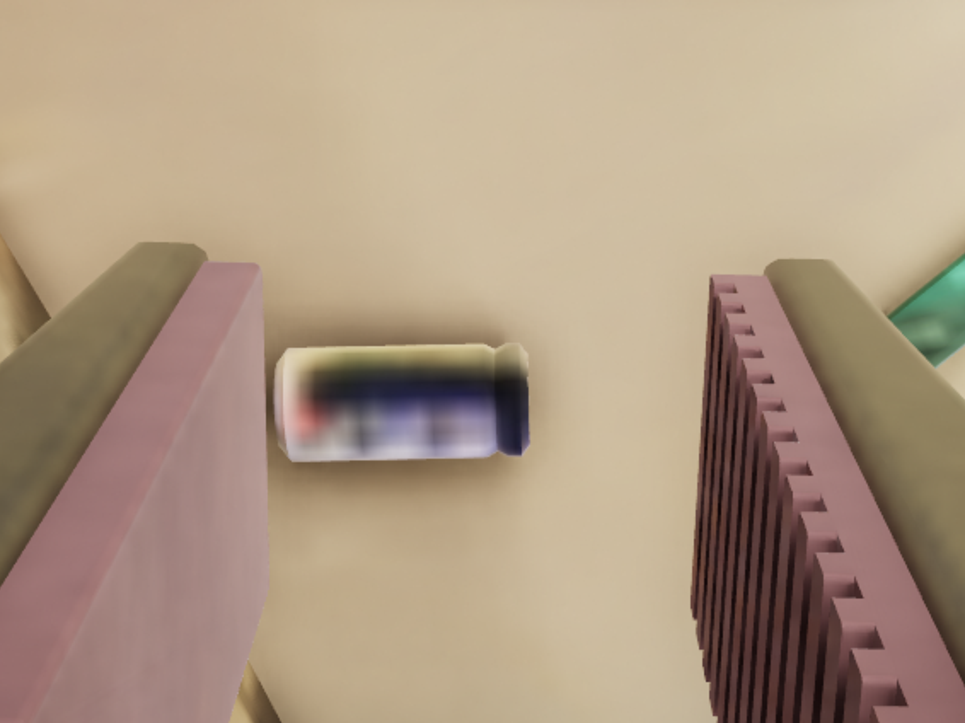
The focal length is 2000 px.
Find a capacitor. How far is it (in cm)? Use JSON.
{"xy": [493, 384], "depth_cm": 14.4}
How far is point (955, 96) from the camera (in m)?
0.144
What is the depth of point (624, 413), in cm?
15.3
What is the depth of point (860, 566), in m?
0.068
